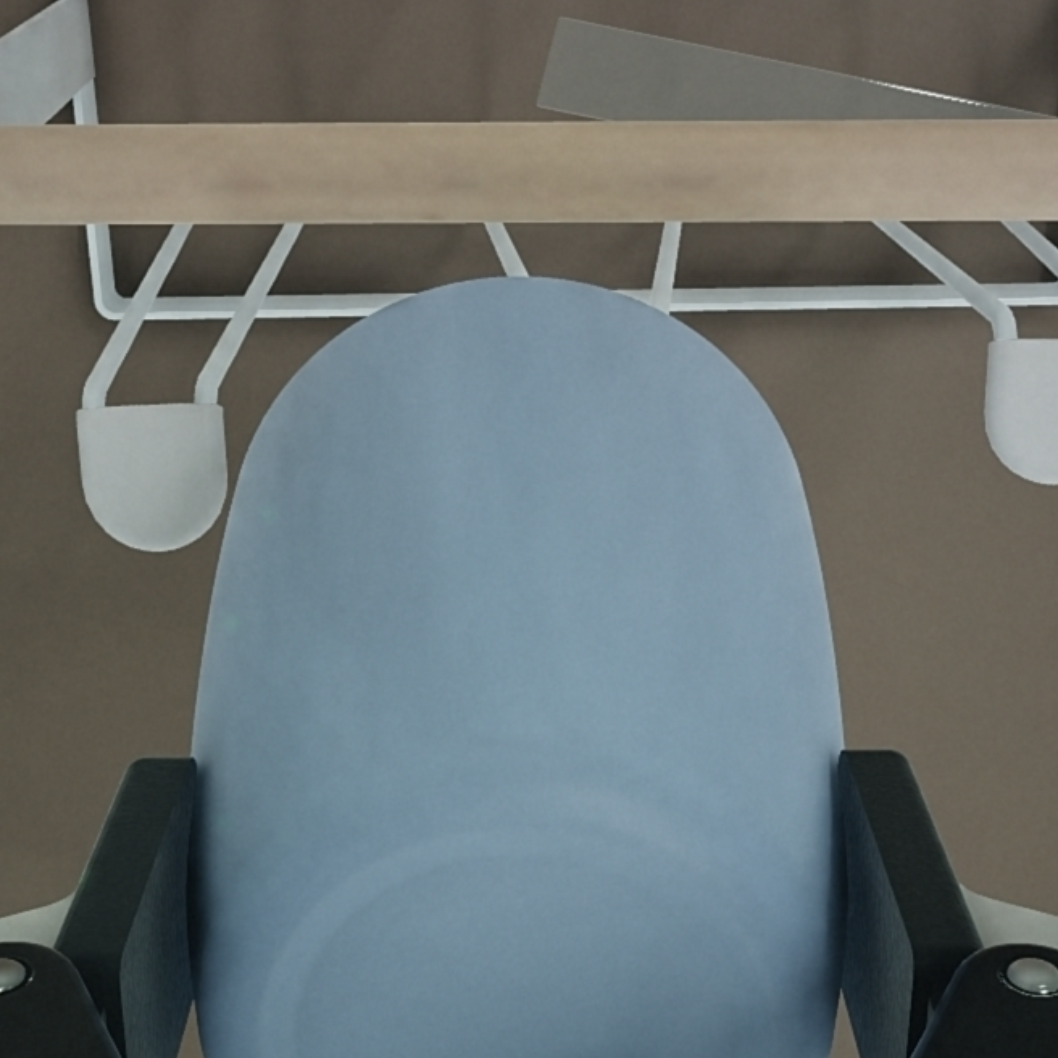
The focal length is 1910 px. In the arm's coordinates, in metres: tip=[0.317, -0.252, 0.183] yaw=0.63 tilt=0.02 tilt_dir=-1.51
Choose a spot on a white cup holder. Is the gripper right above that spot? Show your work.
White cup holder: pixel (10, 166)
Where the gripper would land: (534, 209)
Gap right in the image ≈ -0.072 m
Gap up in the image ≈ 0.045 m
Image right, in the arm's axes = (cos(yaw), sin(yaw)) = (cos(0.63), sin(0.63)) = (0.808, 0.589)
Image up, in the arm's axes = (-sin(yaw), cos(yaw)) = (-0.589, 0.808)
Move = gap right × image right + gap up × image up = -0.072 × (0.808, 0.589) + 0.045 × (-0.589, 0.808) = (-0.085, -0.006) m
New position = tip + move = (0.317, -0.252) + (-0.085, -0.006) = (0.232, -0.258) m
Length of the move = √((-0.085)² + (-0.006)²) = 0.085 m
Lined up (within 0.02 m)? 0.085 ≥ 0.02, so no
